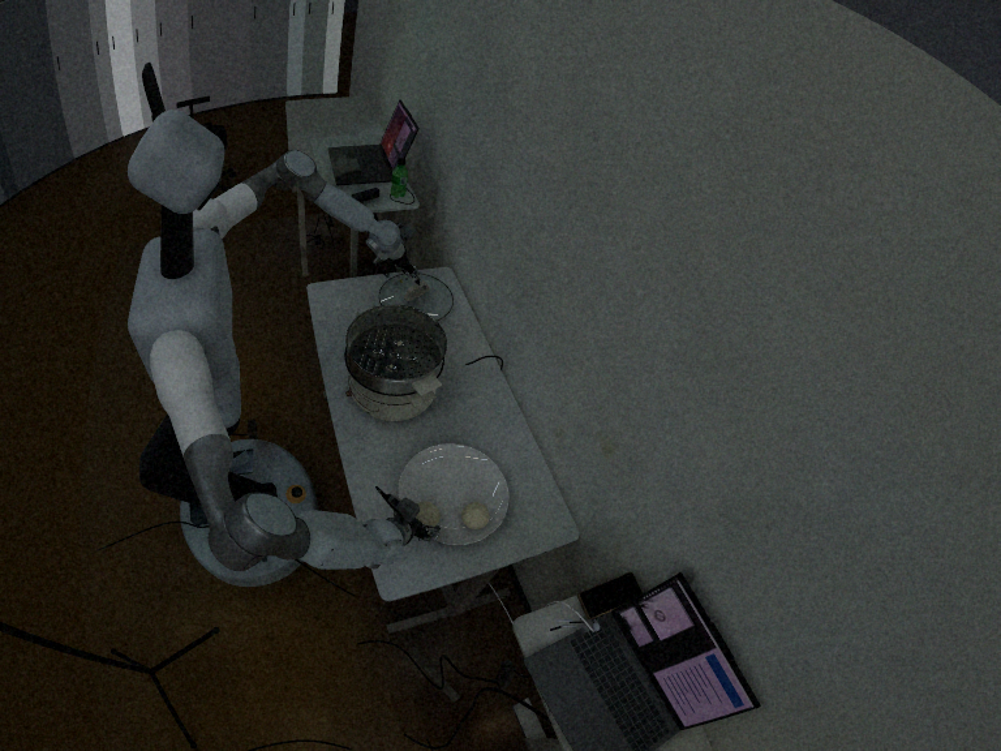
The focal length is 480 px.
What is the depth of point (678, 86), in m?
0.731
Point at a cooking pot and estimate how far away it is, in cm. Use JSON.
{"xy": [399, 398], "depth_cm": 135.5}
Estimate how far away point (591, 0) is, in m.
0.859
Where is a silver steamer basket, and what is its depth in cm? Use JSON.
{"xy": [411, 318], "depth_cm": 149.1}
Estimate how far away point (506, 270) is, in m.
1.514
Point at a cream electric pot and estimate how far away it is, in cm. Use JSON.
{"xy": [382, 410], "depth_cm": 139.5}
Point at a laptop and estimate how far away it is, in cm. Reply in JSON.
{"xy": [652, 691], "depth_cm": 93.5}
